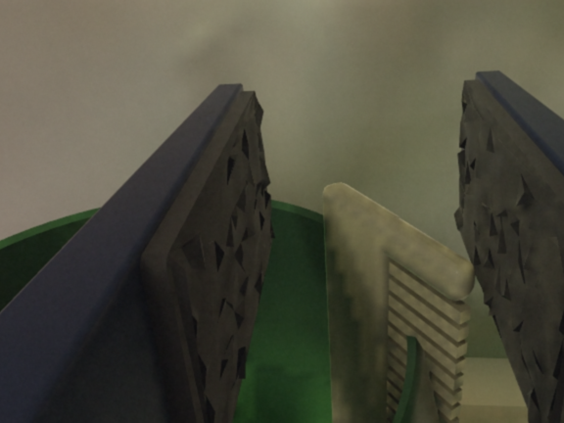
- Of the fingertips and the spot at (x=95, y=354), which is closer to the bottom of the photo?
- the spot at (x=95, y=354)
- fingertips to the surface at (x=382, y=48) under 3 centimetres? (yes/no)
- no
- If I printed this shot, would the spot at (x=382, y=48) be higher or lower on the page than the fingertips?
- higher
